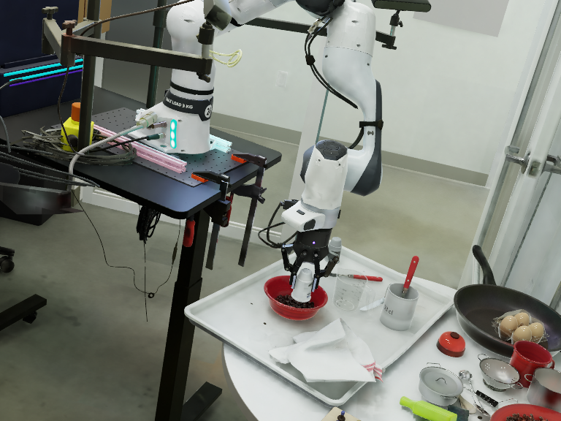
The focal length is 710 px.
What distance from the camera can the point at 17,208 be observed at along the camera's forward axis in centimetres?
165.3

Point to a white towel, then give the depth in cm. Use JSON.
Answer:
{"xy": [328, 363], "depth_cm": 150.7}

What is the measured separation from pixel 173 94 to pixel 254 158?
0.891 ft

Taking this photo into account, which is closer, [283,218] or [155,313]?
[283,218]

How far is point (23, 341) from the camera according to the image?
2.630 metres

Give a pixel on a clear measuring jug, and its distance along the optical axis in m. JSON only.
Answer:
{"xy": [350, 286], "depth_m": 1.791}

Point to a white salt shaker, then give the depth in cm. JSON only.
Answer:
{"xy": [304, 283], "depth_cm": 161.9}

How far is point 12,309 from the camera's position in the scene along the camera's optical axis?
2642mm

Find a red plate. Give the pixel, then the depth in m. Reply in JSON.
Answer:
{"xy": [527, 410], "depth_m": 1.567}

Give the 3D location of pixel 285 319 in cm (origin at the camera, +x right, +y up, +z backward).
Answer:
(1.4, -26.8, -174.9)

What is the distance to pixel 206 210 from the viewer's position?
1763 mm

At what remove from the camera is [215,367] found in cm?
270.2

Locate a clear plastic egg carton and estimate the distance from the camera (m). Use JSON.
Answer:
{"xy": [515, 321], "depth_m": 1.813}

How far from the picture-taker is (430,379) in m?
1.577

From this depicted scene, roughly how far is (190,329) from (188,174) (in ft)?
1.741

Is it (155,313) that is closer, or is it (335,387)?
(335,387)

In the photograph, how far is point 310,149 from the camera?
1.593 m

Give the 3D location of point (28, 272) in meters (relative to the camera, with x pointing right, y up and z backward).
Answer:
(-1.086, -0.266, -3.058)

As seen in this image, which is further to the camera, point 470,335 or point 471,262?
point 471,262

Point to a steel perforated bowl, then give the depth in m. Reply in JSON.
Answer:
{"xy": [501, 380], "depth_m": 1.676}

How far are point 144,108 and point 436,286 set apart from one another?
3.402 ft

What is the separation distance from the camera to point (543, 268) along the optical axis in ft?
8.917

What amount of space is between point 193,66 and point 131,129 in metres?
0.601
